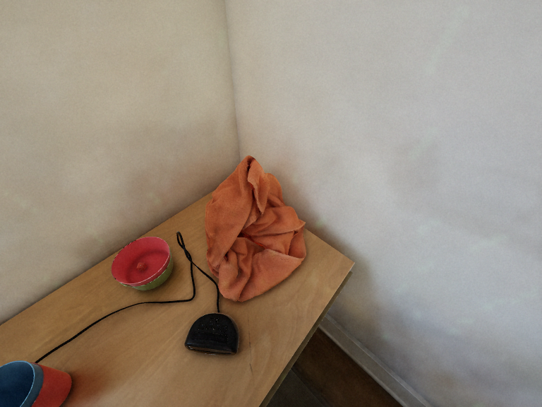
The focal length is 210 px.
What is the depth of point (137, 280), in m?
0.48
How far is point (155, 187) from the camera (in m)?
0.56
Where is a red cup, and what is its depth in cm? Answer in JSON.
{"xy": [61, 384], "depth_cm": 34.2}
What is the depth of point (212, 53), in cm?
49.5
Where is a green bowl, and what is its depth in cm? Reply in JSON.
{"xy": [152, 283], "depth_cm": 45.7}
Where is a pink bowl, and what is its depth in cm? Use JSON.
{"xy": [155, 265], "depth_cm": 50.8}
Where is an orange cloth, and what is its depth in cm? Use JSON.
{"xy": [254, 227], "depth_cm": 50.7}
